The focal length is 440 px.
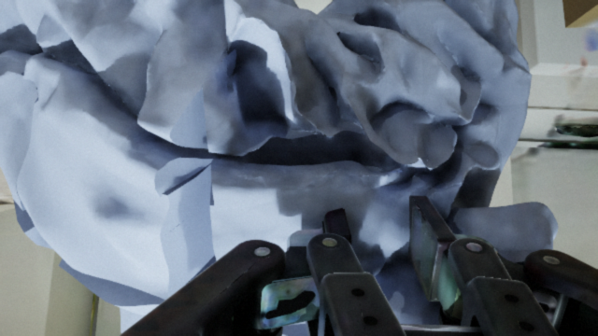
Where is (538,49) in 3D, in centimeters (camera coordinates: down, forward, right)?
(-49.5, 183.3, 99.5)

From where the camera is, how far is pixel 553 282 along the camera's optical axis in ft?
0.36

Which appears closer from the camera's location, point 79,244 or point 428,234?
point 428,234

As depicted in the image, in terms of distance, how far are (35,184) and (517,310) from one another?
0.571 ft

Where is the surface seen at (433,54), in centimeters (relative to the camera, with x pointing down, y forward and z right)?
(-4.0, 15.5, 4.7)

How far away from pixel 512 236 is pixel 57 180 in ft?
0.54

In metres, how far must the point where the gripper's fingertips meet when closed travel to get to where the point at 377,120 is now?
0.04

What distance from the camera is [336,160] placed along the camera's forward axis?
0.19m

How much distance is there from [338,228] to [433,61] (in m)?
0.07

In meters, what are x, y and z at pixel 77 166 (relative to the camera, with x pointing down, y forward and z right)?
(-0.001, 0.156, -0.078)

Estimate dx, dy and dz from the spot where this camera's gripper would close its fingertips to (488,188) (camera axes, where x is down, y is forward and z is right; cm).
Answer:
(-1.1, 1.7, 5.2)

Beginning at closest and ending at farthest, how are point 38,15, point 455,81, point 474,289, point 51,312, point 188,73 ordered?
point 474,289
point 188,73
point 455,81
point 38,15
point 51,312

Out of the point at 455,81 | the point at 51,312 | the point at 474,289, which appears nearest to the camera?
the point at 474,289

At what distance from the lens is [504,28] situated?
7.55 inches

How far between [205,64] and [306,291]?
0.08 m

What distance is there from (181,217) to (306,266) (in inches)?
2.17

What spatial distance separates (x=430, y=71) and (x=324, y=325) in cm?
9.8

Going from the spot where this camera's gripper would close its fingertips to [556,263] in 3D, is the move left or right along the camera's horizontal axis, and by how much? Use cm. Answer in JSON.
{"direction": "right", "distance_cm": 4.0}

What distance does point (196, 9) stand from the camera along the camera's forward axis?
0.15m

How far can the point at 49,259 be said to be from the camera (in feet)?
5.40

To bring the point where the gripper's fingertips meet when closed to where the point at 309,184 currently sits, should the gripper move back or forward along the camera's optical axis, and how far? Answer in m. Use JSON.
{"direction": "back", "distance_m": 0.023}

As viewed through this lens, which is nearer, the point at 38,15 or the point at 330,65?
the point at 330,65

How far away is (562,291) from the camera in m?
0.11

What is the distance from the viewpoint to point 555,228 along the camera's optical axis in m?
0.16

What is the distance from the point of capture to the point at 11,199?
1043 mm

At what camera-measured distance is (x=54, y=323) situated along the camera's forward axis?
65.99 inches
